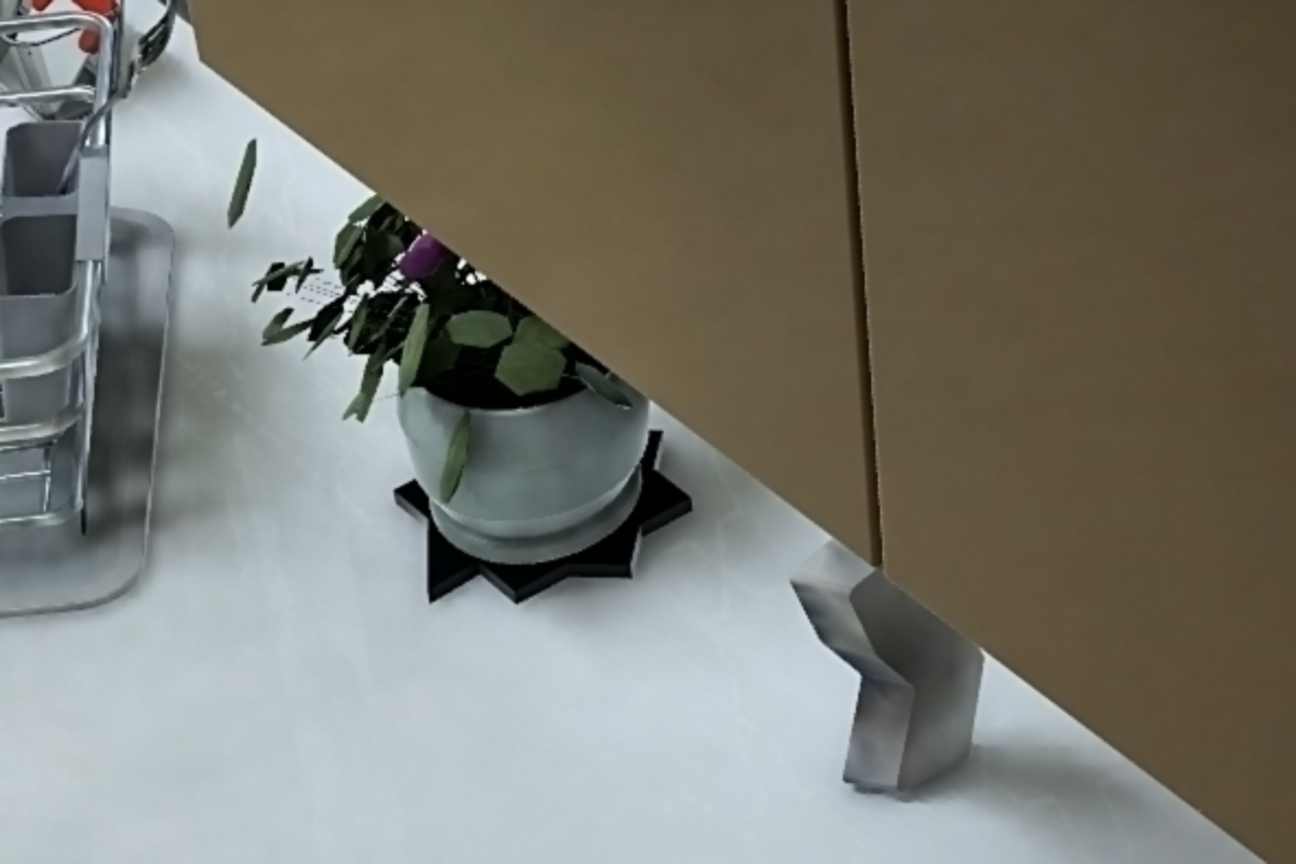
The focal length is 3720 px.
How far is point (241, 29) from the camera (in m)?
1.278
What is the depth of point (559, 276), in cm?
116.6
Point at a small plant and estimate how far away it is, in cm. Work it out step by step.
Position in the image: (500, 383)
Endpoints: (328, 304), (621, 524)
Span in the image = sqrt((621 - 328)^2 + (524 - 304)^2) = 366 px
True span: about 17.5 cm
Depth = focal length * true span / span in the image = 3720 * 17.5 / 366 = 177.9 cm
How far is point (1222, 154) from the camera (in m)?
0.857
